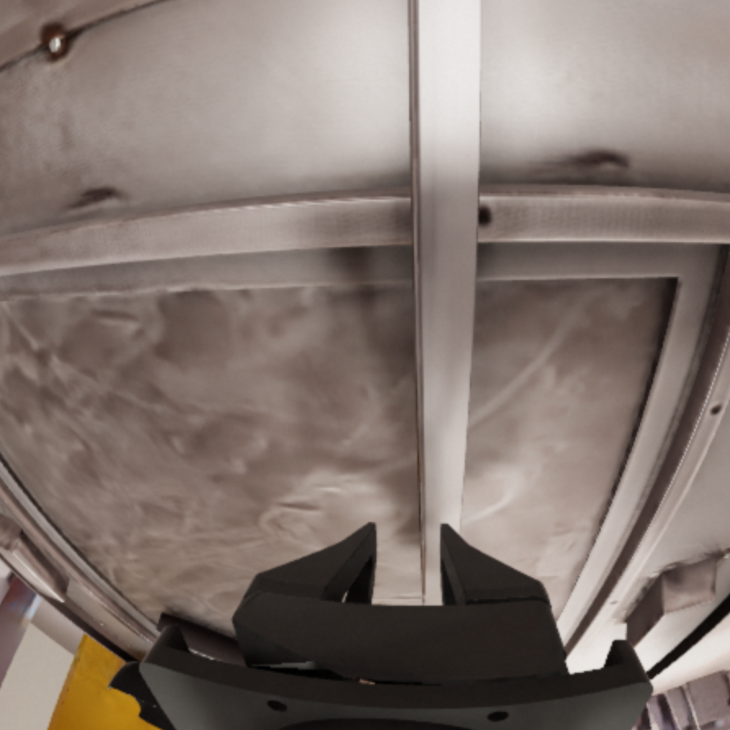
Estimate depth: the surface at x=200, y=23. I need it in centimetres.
11.2 cm from the camera.

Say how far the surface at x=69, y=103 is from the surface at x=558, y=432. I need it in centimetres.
Just about 26.2 cm.

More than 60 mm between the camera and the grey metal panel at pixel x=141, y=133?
yes

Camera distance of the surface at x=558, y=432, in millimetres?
The surface at x=558, y=432 sits about 199 mm away.

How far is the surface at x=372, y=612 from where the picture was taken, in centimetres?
Estimated at 8.8 cm.

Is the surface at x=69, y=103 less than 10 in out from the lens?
yes

